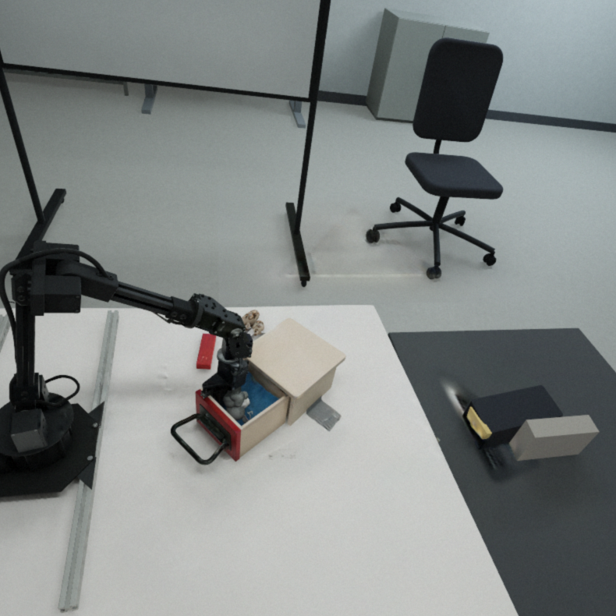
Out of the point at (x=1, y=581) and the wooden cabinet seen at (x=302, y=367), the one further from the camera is the wooden cabinet seen at (x=302, y=367).
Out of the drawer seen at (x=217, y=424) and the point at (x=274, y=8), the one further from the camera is the point at (x=274, y=8).
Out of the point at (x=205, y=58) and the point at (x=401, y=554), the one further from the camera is the point at (x=205, y=58).
